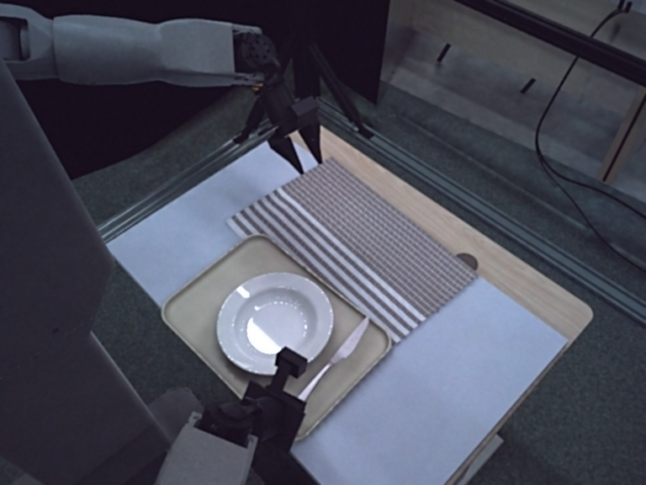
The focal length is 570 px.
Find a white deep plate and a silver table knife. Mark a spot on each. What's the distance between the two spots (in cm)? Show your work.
White deep plate: pixel (272, 309), depth: about 108.2 cm
Silver table knife: pixel (354, 339), depth: about 100.9 cm
Offset across the image: about 15.6 cm
Depth offset = 108.2 - 100.9 = 7.3 cm
Straight-line distance = sqrt(offset across the image^2 + depth offset^2) = sqrt(15.6^2 + 7.3^2) = 17.2 cm
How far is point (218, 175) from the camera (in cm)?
132.2
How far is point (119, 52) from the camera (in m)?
0.894
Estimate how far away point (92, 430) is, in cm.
74.4
